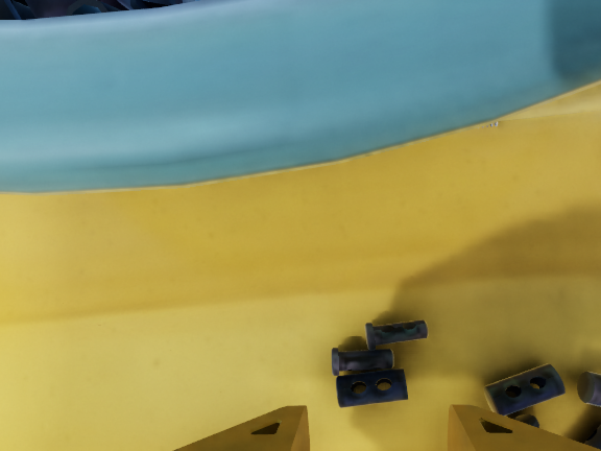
> How much should the end effector move right or left, up or down, and forward or back to get to pixel (58, 248)?
(a) left 98 millimeters, down 20 millimeters, forward 43 millimeters (b) right 98 millimeters, down 20 millimeters, forward 43 millimeters (c) right 98 millimeters, up 20 millimeters, forward 43 millimeters (d) left 98 millimeters, up 20 millimeters, forward 43 millimeters
(d)
> How much space is there between your fingertips and the dark plug seen at (367, 357)?
(a) 36 millimeters (b) 111 millimeters (c) 64 millimeters (d) 21 millimeters
(d)
> What is the separation between the fingertips and pixel (33, 363)?
(a) 555 millimeters (b) 181 millimeters (c) 103 millimeters (d) 317 millimeters
(c)
> In the robot's wrist image, does the tool tip move up or down to aim at pixel (14, 424)?
(a) up (b) down
(b)
> how far till the fingertips are even with pixel (14, 424)
(a) 30 millimeters (b) 51 millimeters (c) 17 millimeters (d) 89 millimeters
(c)
> is pixel (14, 424) left of the jaws
(a) Yes (b) No
(a)
